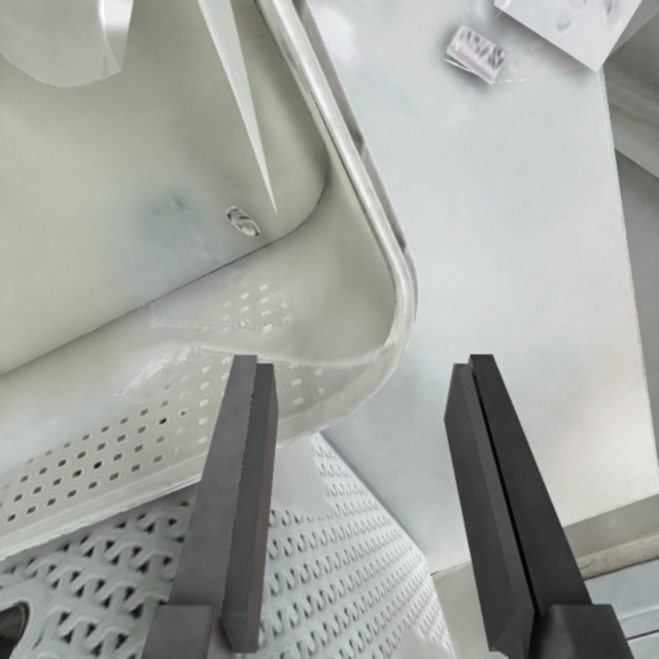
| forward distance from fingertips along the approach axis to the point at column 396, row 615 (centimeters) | 4.6 |
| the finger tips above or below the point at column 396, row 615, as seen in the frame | above |
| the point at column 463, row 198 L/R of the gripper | right |
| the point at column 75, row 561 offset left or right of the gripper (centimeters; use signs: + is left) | +9.8 |
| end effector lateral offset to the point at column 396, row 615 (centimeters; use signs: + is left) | -3.5 |
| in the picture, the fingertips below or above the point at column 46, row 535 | above |
